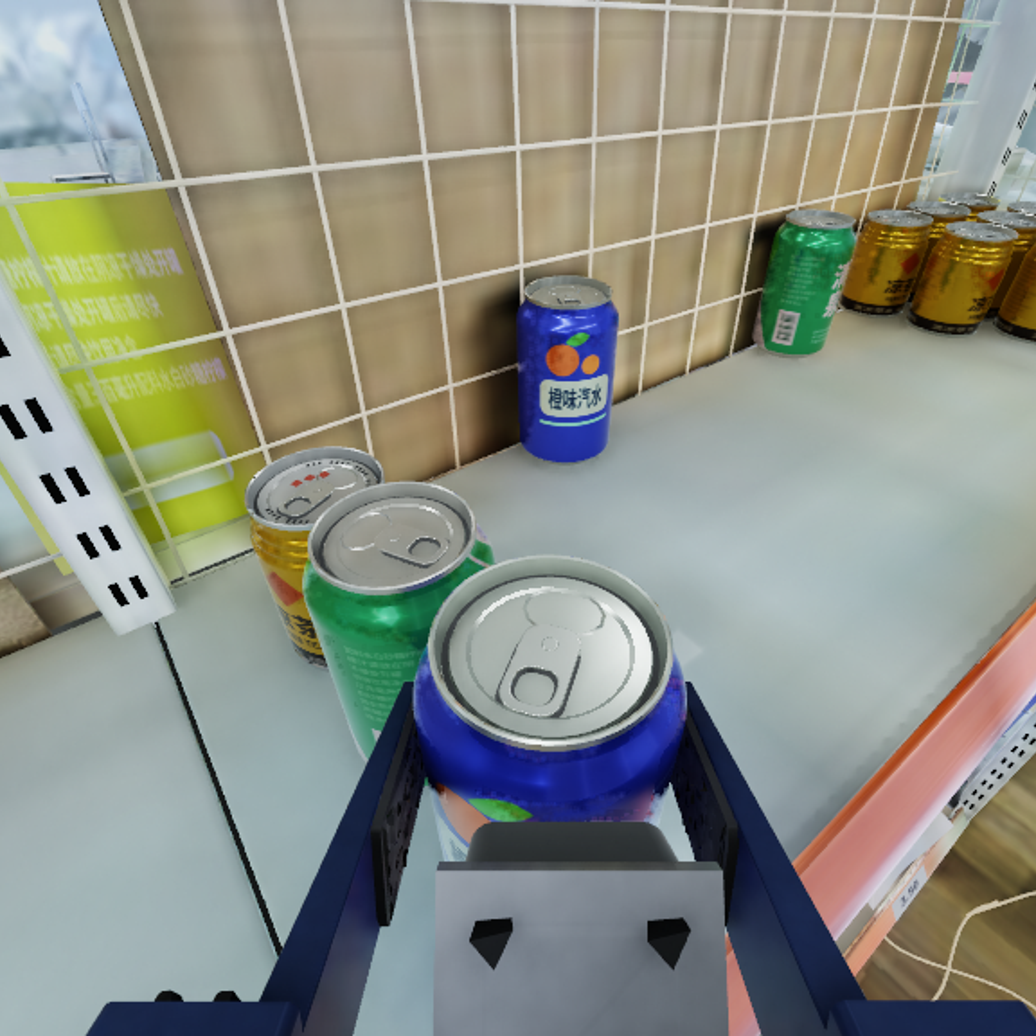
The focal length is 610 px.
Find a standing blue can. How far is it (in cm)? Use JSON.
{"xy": [554, 416], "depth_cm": 40.2}
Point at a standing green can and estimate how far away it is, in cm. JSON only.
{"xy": [801, 312], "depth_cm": 53.2}
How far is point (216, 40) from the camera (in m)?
0.264
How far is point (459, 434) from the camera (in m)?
0.438
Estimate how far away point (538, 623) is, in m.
0.147
